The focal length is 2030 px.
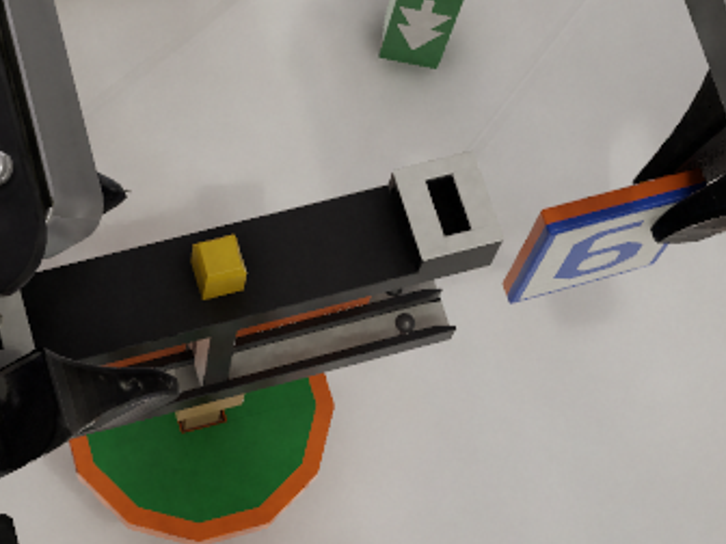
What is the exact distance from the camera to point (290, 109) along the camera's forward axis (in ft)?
2.550

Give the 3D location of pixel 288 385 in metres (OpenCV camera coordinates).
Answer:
(-0.025, 0.039, 0.694)

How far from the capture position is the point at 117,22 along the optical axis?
2.559ft

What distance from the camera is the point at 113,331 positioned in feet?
1.813

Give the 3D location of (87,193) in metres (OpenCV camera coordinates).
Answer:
(-0.058, -0.017, 0.427)

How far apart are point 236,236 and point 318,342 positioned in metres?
0.083

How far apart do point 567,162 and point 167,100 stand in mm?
155

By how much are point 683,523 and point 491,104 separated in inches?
6.86

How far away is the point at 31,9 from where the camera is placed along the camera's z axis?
43.5cm

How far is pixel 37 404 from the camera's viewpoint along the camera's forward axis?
48.5cm

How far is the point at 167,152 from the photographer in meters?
0.766

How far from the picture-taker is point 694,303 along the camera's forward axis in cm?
77.2

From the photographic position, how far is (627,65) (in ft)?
2.626

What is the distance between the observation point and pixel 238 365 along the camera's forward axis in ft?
2.080

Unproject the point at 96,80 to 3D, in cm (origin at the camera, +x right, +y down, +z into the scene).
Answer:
(-10.2, -7.3, 77.1)
